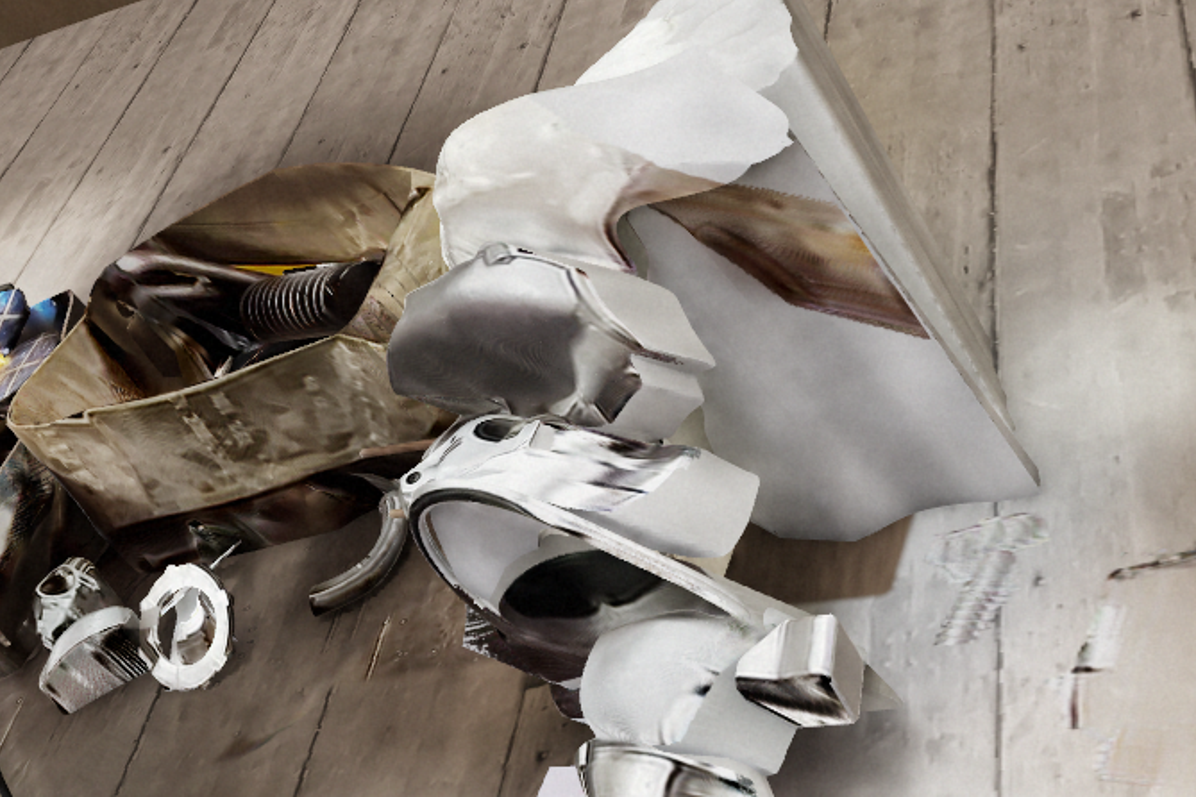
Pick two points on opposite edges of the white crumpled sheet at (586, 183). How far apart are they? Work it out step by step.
True size ≈ 23.4 cm
Opposite edges: (440, 228), (788, 123)
Apparent size = √((788 - 440)² + (228 - 123)²) = 363 px
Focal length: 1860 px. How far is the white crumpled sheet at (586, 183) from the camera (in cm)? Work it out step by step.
Distance from the camera = focal length × true size / apparent size = 1860 × 23.4 / 363 = 119.9 cm
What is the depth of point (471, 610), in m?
1.21
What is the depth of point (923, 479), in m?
1.28
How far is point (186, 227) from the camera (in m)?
1.70
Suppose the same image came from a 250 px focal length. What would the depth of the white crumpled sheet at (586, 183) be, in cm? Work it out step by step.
Distance from the camera = focal length × true size / apparent size = 250 × 23.4 / 363 = 16.1 cm
